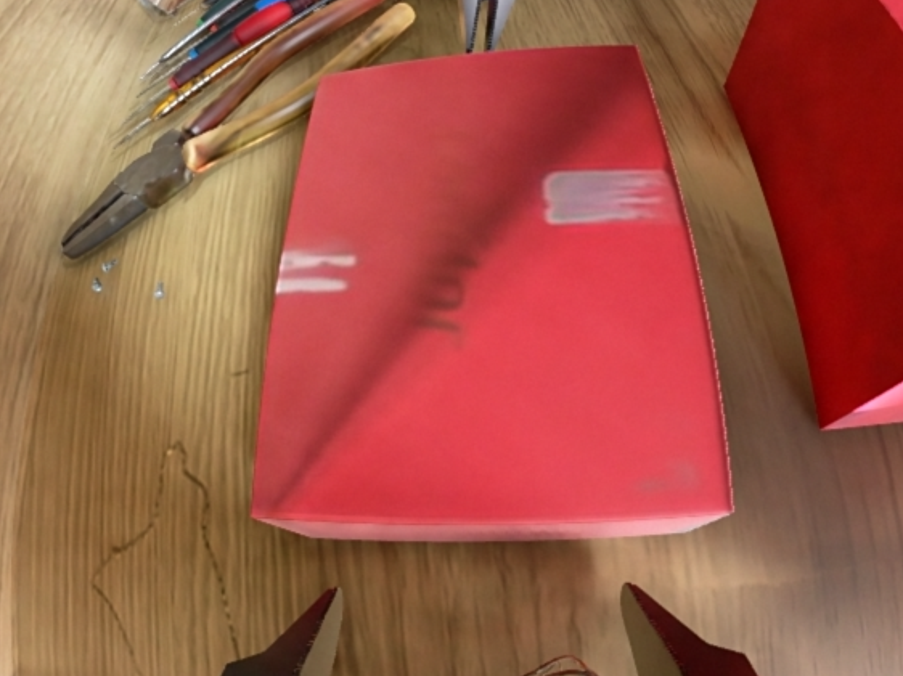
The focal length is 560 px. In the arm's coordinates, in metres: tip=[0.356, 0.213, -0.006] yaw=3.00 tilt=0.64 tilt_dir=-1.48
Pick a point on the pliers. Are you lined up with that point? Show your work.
Pliers: at (89, 230)
Spot straight below the gripper: (490, 592)
Offset right in the picture ≈ -0.158 m
Offset up in the picture ≈ 0.123 m
Picture right, in the arm's axes = (cos(yaw), sin(yaw)) = (cos(3.00), sin(3.00)) = (-0.990, 0.141)
Picture up, in the arm's axes = (-sin(yaw), cos(yaw)) = (-0.141, -0.990)
Move = offset right × picture right + offset up × picture up = -0.158 × (-0.990, 0.141) + 0.123 × (-0.141, -0.990) = (0.139, -0.144) m
Target = tip + move = (0.356, 0.213) + (0.139, -0.144) = (0.495, 0.069) m
Distance to move = √(0.139² + (-0.144)²) = 0.200 m
Lined up (within 0.02 m)? 0.200 ≥ 0.02, so no
